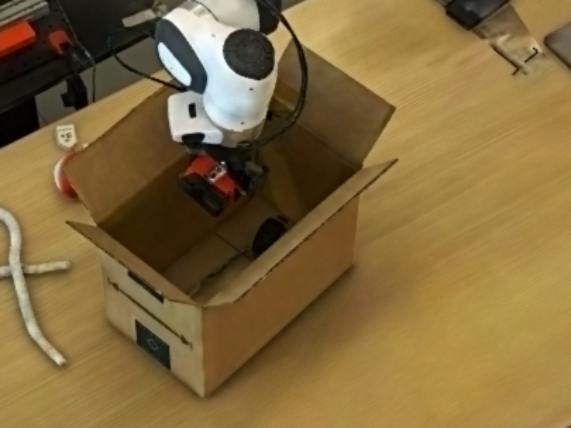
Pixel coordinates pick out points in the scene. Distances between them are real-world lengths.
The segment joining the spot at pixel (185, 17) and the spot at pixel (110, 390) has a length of 0.6 m.
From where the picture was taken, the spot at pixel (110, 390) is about 2.7 m away.
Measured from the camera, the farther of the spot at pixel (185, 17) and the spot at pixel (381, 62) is the spot at pixel (381, 62).
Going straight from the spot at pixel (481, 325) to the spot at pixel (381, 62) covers 0.5 m.
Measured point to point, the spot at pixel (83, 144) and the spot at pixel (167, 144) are 0.4 m apart.
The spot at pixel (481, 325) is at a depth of 2.8 m.
